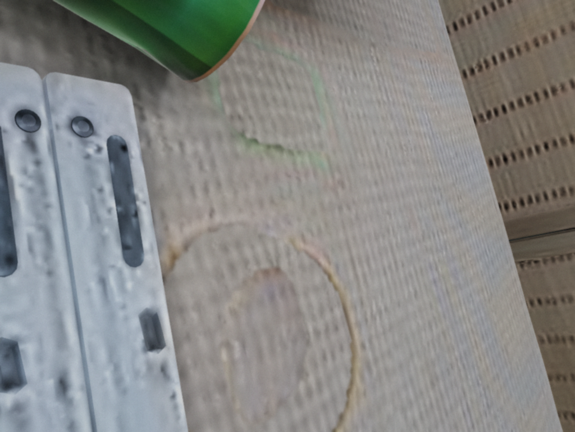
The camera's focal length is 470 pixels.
Prompt: Please report the distance between the lens and the point at <34, 401>.
1: 7.9 inches
2: 5.1 inches
Response: 2: 5.1 inches

Prompt: i need the depth for the point at <130, 127>
1: 10.6 inches
2: 6.8 inches
Response: 2: 6.8 inches

Prompt: Is the point at <66, 356> less than 3 inches away from where the picture was taken?
1: Yes
2: No
Response: 2: No

